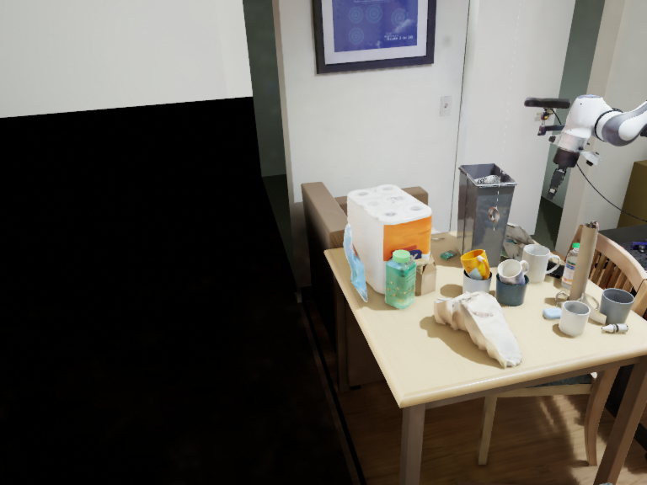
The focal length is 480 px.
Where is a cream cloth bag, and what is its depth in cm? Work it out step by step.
Location: (489, 319)
Opposite edges: (471, 340), (496, 302)
Apparent size = √((496 − 471)² + (340 − 302)²) = 45 px
Actual size ≈ 13.8 cm
Distance = focal length × actual size / apparent size = 480 × 13.8 / 45 = 147.2 cm
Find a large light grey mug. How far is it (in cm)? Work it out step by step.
Location: (542, 254)
Opposite edges: (540, 245), (540, 282)
Apparent size = 282 − 245 = 37 px
Actual size ≈ 13.5 cm
Distance = focal length × actual size / apparent size = 480 × 13.5 / 37 = 175.1 cm
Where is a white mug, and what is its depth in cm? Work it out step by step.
Location: (506, 273)
Opposite edges: (513, 259), (513, 285)
Apparent size = 285 − 259 = 26 px
Actual size ≈ 9.1 cm
Distance = focal length × actual size / apparent size = 480 × 9.1 / 26 = 168.0 cm
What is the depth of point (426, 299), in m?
1.692
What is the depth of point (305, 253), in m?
2.924
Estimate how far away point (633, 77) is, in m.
2.879
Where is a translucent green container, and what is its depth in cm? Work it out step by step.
Location: (398, 285)
Opposite edges: (385, 282), (415, 284)
Apparent size = √((415 − 385)² + (284 − 282)²) = 30 px
Actual size ≈ 10.2 cm
Distance = focal length × actual size / apparent size = 480 × 10.2 / 30 = 163.2 cm
